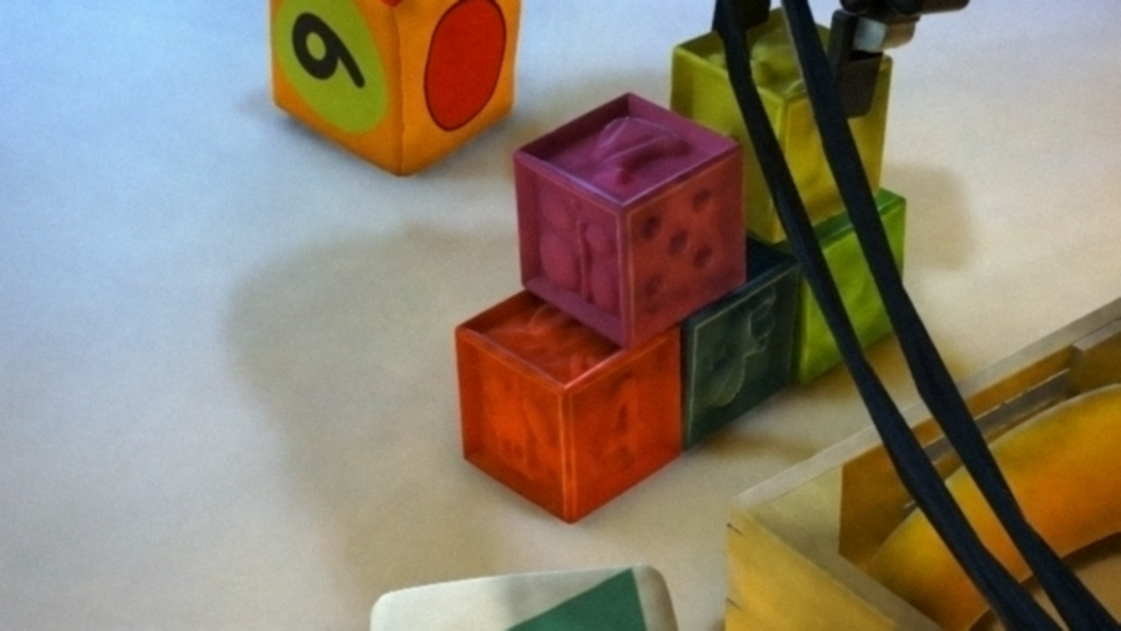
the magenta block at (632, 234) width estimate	7.4 cm
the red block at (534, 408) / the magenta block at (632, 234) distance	6.6 cm
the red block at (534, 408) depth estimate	67.4 cm
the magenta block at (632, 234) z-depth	65.4 cm
